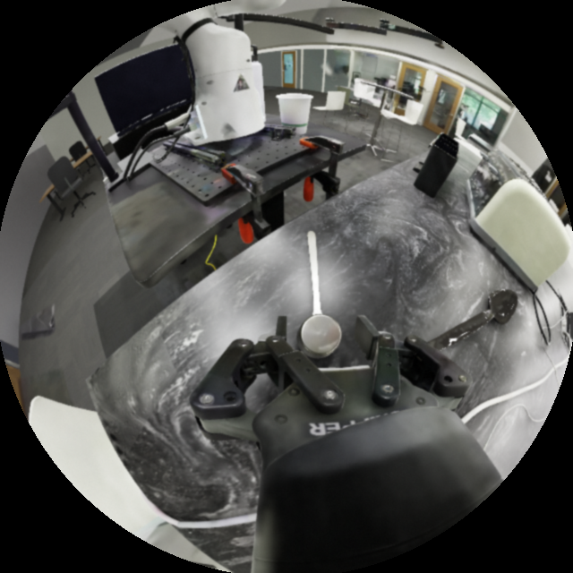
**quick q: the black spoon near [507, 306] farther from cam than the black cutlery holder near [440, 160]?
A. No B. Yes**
A.

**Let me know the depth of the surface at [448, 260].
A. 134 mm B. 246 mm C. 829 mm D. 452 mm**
B.

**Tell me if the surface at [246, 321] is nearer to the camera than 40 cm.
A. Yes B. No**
A.

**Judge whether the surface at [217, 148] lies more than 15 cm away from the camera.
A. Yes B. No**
A.

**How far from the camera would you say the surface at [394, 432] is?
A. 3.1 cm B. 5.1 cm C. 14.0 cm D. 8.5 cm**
A.

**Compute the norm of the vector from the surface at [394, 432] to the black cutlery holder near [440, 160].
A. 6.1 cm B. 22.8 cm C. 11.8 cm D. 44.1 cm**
D.

